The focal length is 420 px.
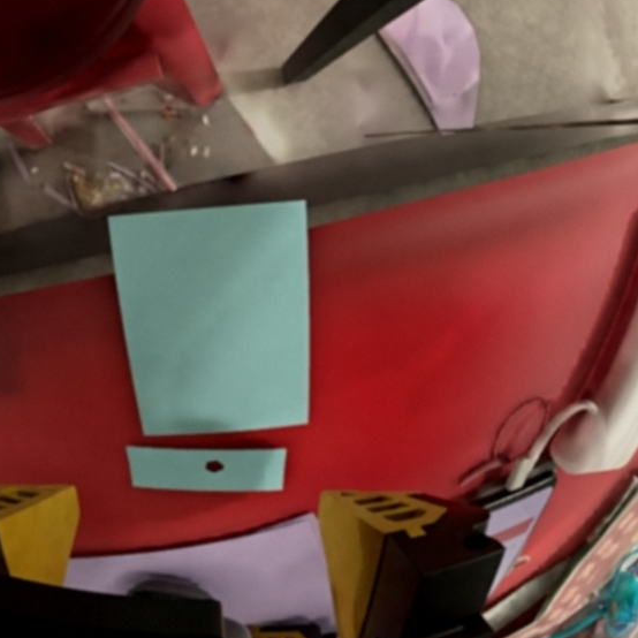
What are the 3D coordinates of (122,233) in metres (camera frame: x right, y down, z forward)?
(-0.061, -0.026, 0.118)

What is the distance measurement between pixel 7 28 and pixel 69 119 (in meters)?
0.498

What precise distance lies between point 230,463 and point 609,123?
0.313 metres

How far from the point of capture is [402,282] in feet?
0.498

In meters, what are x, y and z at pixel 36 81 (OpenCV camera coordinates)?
(-0.245, -0.205, 0.260)

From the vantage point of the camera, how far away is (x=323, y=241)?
5.50 inches

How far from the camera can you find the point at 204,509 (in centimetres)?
17.6

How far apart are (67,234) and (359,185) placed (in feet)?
2.091

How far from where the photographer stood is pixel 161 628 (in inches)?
1.89

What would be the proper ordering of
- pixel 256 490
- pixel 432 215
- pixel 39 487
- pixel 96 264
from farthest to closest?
pixel 96 264 → pixel 256 490 → pixel 432 215 → pixel 39 487

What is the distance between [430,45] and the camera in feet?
2.476

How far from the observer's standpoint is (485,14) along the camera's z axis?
788 millimetres

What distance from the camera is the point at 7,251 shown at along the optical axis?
0.719m

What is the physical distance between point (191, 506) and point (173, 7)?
51.4cm

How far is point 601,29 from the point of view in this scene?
887mm

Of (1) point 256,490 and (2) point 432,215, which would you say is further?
(1) point 256,490

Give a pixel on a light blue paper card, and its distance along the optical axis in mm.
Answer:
(213,294), 133 mm

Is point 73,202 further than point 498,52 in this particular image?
No
